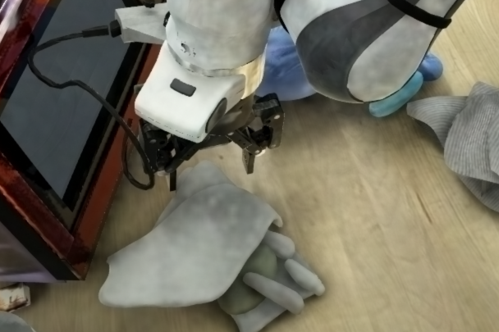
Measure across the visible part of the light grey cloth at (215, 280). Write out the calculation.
Physical span: about 15.1 cm
Opposite edges: (154, 227), (267, 324)
Span in pixels = sqrt((267 - 154)^2 + (324 - 227)^2) = 149 px
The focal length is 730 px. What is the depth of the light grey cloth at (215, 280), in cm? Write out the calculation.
Distance from the camera = focal length * physical span / span in pixels = 730 * 15.1 / 149 = 74.0 cm
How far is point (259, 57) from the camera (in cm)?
61.9
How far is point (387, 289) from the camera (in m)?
0.703
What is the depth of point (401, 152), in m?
0.808
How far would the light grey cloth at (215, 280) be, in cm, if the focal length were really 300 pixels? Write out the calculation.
Distance from the camera = focal length * physical span / span in pixels = 300 * 15.1 / 149 = 30.4 cm
